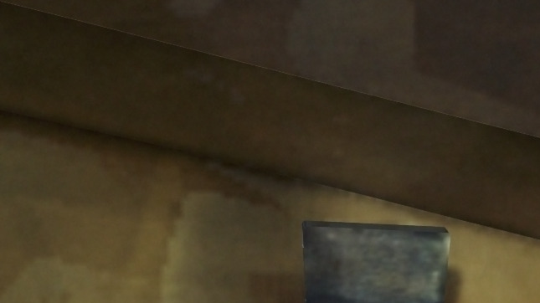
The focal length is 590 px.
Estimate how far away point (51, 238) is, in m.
0.189
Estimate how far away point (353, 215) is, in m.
0.211
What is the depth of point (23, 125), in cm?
20.3
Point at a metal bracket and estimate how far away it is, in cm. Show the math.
Pixel: (403, 284)
Endpoints: (304, 295), (444, 301)
Span in pixels = sqrt((444 - 304)**2 + (301 - 295)**2) = 140 px
Real span ~ 3.8 cm
Distance = focal length * real span / span in pixels = 590 * 3.8 / 140 = 16.0 cm
